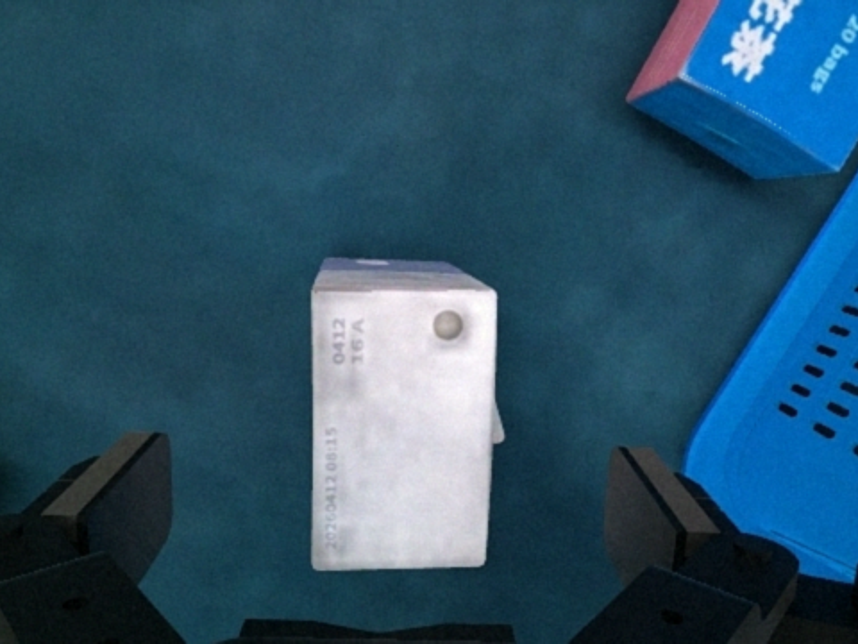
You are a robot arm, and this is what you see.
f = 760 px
Q: To center the gripper on point [790, 426], go left or right?
A. right
B. left
A: A
Q: 5 cm forward along the gripper axis — would that still leave it short of the blue basket at [749, 440]?
A. Yes
B. No
A: A
Q: Exercise: find the lateral displacement from the fingertips to the blue basket at [749, 440].
A. 11.7 cm left
B. 11.7 cm right
A: B
Q: How far does the TCP still need to travel forward to reach the level of point [790, 426]?
A. 8.2 cm
B. 4.9 cm
A: A
